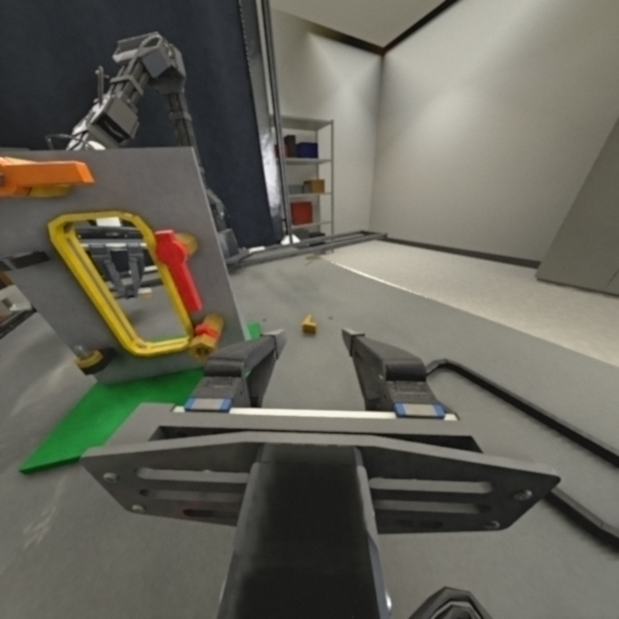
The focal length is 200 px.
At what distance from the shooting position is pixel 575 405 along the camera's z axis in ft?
0.64

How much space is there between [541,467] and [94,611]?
230 millimetres

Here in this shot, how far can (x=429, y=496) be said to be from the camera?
66mm

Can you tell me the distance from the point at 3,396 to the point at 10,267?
0.23 meters

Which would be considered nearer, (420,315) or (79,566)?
(79,566)

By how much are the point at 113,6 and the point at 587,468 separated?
1.12m

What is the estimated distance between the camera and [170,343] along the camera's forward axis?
238mm

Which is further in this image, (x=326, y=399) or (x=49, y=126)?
(x=49, y=126)

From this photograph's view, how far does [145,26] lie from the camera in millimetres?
501

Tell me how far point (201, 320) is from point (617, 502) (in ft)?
1.20

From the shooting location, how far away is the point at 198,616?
0.11m

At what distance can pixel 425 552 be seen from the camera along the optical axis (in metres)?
0.12

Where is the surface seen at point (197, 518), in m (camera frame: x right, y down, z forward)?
(-0.046, 0.086, 0.082)

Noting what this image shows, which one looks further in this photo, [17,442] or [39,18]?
[39,18]

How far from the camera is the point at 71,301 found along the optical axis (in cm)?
19.1

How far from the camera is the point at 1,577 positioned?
0.12m

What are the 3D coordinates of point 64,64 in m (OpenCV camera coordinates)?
(-0.574, -0.576, 0.467)
